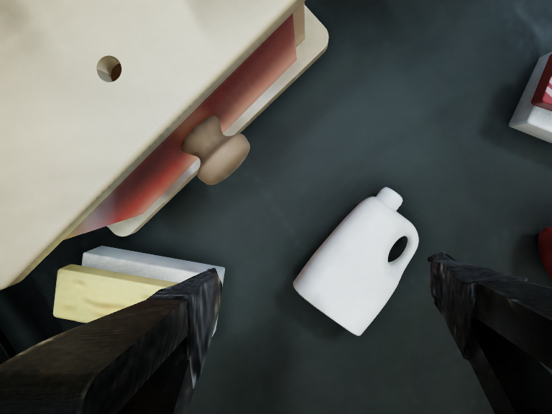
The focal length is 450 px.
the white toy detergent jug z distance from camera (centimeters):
21
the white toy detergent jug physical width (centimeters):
4
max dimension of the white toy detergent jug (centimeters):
6
